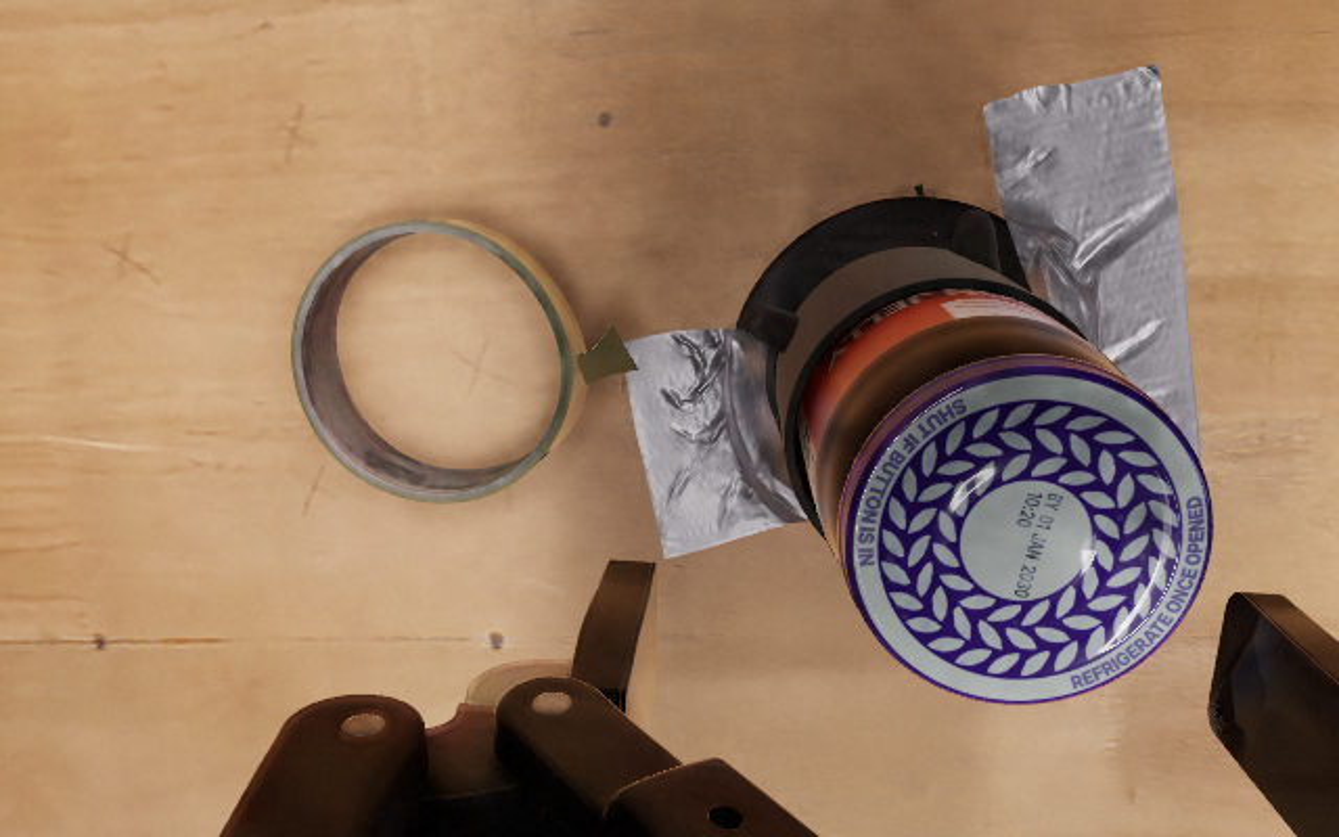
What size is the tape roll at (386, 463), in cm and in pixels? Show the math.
Physical size ≈ 8.2 cm
Edge pixels: (337, 249), (539, 461)
Size in pixels = √((539 - 337)² + (461 - 249)²) = 293 px
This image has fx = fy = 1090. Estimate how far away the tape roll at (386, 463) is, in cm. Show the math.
Depth = focal length × physical size / size in pixels = 1090 × 8.2 / 293 = 30.5 cm
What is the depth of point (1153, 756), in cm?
35.5
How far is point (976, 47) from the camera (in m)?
0.303
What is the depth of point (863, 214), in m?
0.313
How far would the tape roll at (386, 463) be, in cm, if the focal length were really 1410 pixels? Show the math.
Depth = focal length × physical size / size in pixels = 1410 × 8.2 / 293 = 39.5 cm
